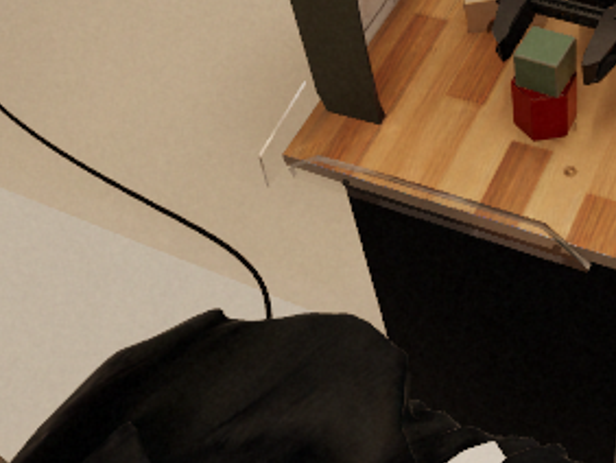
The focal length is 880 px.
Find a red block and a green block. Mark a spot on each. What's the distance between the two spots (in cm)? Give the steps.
Red block: at (531, 121), depth ≈ 57.0 cm
Green block: at (547, 64), depth ≈ 53.4 cm
Difference across the image ≈ 3.3 cm
Depth difference = 57.0 - 53.4 = 3.6 cm
Straight-line distance = √(difference across the image² + depth difference²) = √(3.3² + 3.6²) = 4.9 cm
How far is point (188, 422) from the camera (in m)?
0.489
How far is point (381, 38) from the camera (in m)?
0.679
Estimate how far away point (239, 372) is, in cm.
49.5
